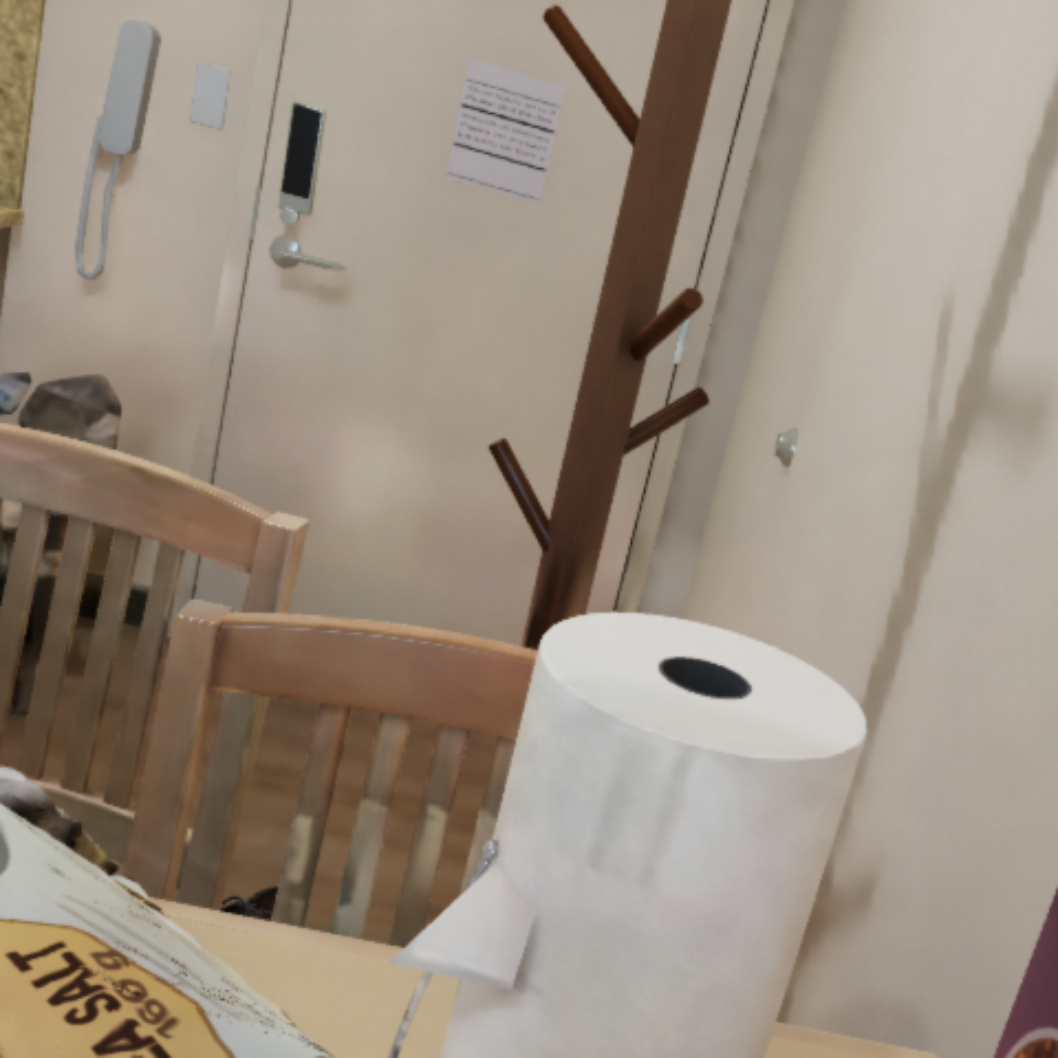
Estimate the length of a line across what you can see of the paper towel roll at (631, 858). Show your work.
Real span ≈ 13.5 cm
Edges: (498, 816), (809, 914)
Apparent span = √((809 − 498)² + (914 − 816)²) = 326 px
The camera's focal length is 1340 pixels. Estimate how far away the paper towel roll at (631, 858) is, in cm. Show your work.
Distance = focal length × real span / apparent span = 1340 × 13.5 / 326 = 55.5 cm
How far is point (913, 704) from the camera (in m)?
1.190
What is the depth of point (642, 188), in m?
1.213
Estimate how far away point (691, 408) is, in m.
1.299
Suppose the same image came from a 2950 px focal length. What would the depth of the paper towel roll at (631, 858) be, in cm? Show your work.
Distance = focal length × real span / apparent span = 2950 × 13.5 / 326 = 122.2 cm
